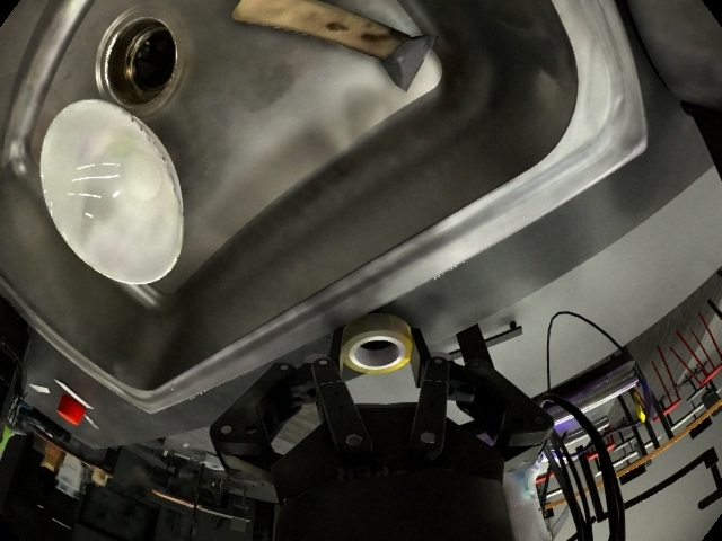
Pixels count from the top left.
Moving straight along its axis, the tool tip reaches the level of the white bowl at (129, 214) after 81 mm.
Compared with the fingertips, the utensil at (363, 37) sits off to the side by 8 mm left.
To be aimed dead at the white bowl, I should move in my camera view up.
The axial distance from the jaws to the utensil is 44 mm.
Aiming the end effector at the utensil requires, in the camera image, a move up.
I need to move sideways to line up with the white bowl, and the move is 254 mm left.
